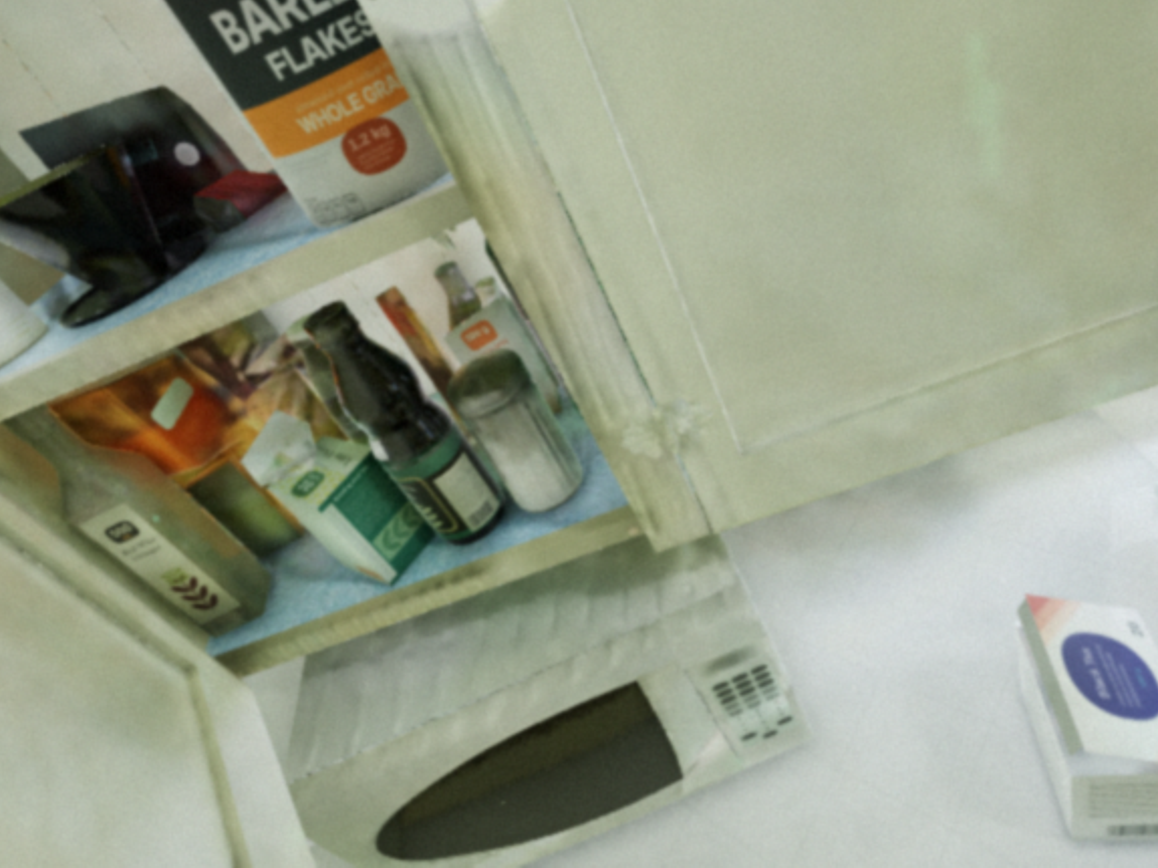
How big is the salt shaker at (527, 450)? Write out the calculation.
Real size: about 15.0 cm
Edge pixels: (473, 358), (560, 505)
Apparent size = sqrt((560 - 473)^2 + (505 - 358)^2) = 171 px
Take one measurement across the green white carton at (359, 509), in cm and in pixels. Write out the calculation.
Real size: about 17.4 cm
Edge pixels: (268, 422), (412, 559)
Apparent size = sqrt((412 - 268)^2 + (559 - 422)^2) = 199 px
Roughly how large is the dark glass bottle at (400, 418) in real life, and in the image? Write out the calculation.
Real size: about 23.4 cm
Edge pixels: (321, 308), (485, 536)
Apparent size = sqrt((485 - 321)^2 + (536 - 308)^2) = 281 px
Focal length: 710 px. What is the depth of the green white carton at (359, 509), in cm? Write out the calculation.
Distance from the camera = focal length * real size / apparent size = 710 * 17.4 / 199 = 62.1 cm
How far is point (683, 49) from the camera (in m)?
0.361
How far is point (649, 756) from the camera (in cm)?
66.3
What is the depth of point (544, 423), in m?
0.589
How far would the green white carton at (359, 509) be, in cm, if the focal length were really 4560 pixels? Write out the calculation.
Distance from the camera = focal length * real size / apparent size = 4560 * 17.4 / 199 = 398.7 cm
